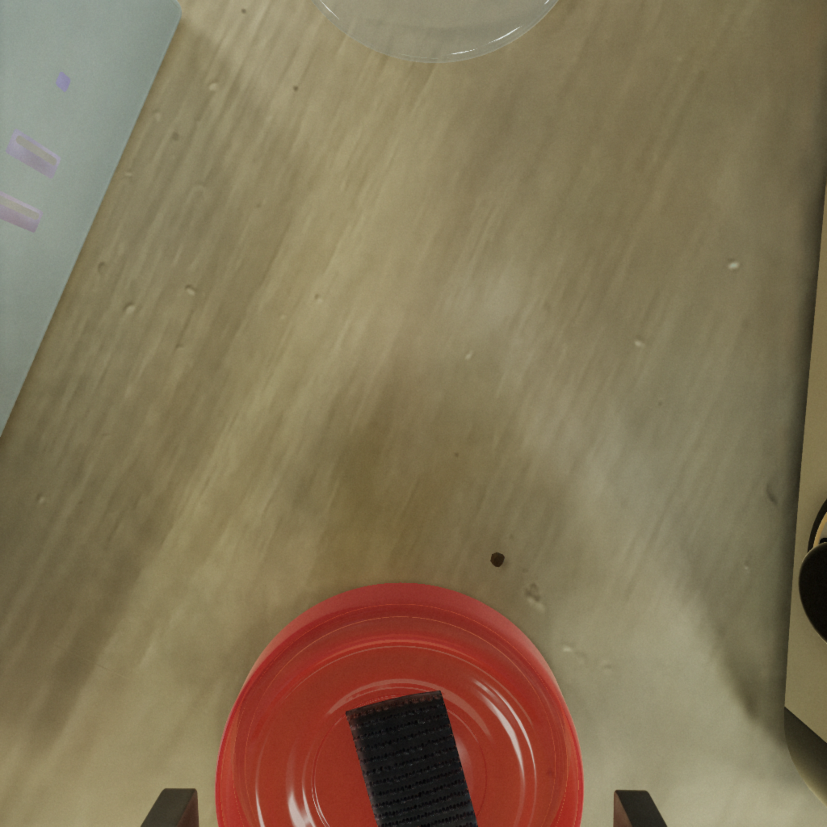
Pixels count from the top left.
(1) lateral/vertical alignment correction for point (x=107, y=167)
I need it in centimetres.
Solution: Just 7.6cm to the left and 14.9cm up.
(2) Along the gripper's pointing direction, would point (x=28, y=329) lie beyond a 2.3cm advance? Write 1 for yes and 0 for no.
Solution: 0
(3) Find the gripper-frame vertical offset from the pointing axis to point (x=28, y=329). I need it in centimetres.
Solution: A correction of 10.8cm up.
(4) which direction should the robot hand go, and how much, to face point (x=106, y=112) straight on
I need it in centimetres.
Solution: Go 7.1cm to the left and 15.9cm up.
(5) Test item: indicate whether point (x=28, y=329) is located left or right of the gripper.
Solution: Left for point (x=28, y=329).
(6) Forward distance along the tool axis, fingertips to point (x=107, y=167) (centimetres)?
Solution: Looks like 1.6cm.
